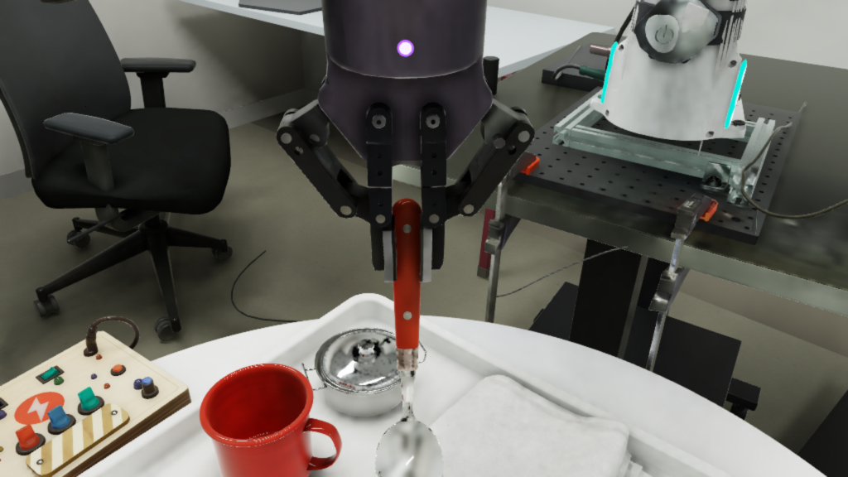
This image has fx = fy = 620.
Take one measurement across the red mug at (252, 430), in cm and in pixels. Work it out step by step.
Physical size ≈ 8.2 cm
Opposite edges: (213, 446), (311, 407)
Apparent size = √((311 − 213)² + (446 − 407)²) = 105 px
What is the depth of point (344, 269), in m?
2.143
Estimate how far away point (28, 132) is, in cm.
157.8
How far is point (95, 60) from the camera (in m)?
1.855
